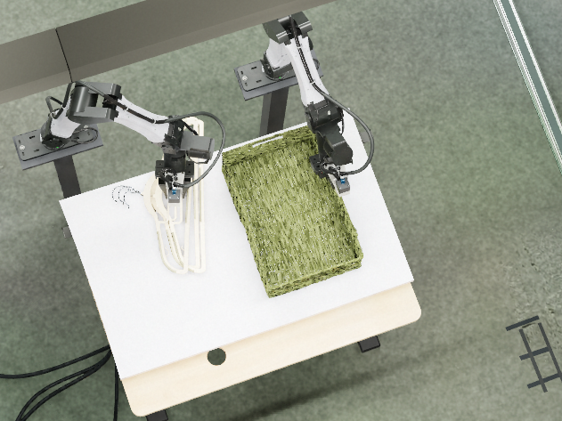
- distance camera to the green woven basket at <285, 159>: 4.53 metres.
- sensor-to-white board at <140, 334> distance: 4.41 metres.
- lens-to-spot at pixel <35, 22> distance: 5.32 metres.
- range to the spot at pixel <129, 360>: 4.39 metres.
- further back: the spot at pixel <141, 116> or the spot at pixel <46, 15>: The spot at pixel <46, 15>.
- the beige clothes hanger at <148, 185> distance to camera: 4.49 metres.
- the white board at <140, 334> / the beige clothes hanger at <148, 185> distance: 0.39 metres.
